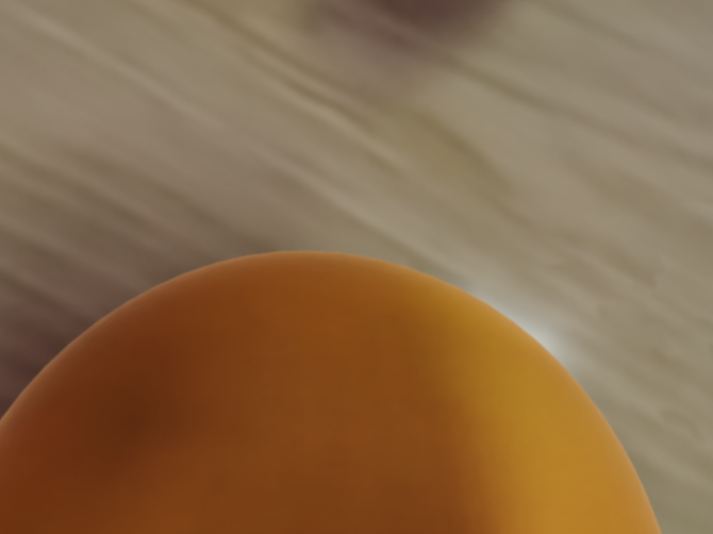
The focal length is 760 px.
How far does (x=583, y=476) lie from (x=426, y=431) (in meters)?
0.016

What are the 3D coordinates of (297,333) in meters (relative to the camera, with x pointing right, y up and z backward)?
(-0.005, -0.006, -0.062)

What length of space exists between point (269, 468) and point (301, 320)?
0.044ft

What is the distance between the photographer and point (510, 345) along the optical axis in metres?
0.070

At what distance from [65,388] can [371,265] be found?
0.098 feet

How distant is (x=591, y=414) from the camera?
2.80 inches

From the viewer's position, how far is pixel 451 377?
0.203 feet

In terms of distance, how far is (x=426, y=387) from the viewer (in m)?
0.060

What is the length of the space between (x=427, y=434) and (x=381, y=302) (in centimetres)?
1.4

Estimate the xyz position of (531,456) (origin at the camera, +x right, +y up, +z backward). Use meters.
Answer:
(0.014, -0.015, -0.060)

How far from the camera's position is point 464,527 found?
55 mm

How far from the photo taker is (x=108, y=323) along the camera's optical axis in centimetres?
7.1

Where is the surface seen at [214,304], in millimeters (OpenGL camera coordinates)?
(-12, -3, -66)

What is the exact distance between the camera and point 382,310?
0.216 feet

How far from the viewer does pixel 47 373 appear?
0.070 meters

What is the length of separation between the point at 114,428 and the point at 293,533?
0.017 metres

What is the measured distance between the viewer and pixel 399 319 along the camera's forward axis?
65mm
